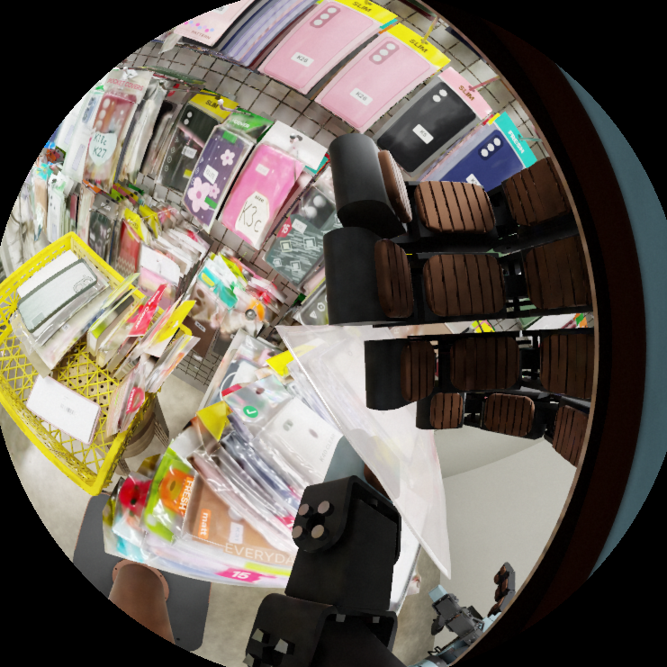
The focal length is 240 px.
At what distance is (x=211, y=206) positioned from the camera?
0.360 metres

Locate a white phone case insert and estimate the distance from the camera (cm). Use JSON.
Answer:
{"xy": [79, 425], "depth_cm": 22.9}

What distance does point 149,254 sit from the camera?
36.8 cm

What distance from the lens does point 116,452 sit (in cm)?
20.6

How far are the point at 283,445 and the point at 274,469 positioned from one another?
2.4cm

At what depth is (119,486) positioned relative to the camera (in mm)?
148

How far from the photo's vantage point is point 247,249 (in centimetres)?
53.0

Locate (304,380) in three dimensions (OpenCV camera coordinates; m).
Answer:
(-0.034, 0.055, 0.280)

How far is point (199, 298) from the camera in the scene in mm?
446

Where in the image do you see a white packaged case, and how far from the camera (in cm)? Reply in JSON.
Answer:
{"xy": [284, 436], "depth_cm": 19.7}

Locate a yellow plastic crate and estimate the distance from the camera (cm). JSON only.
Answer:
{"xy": [105, 468], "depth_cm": 18.1}

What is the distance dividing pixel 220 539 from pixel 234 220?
0.454 meters

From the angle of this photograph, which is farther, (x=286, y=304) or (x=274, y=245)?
(x=286, y=304)

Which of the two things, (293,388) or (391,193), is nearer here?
(391,193)

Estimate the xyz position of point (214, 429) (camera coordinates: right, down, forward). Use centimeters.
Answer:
(-12.1, 9.7, 21.0)

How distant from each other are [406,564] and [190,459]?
0.283 m

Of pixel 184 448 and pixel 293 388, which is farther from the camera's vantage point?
pixel 293 388

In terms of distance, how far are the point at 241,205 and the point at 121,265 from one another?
0.392m

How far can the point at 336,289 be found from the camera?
4.6 cm

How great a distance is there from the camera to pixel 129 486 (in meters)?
0.149
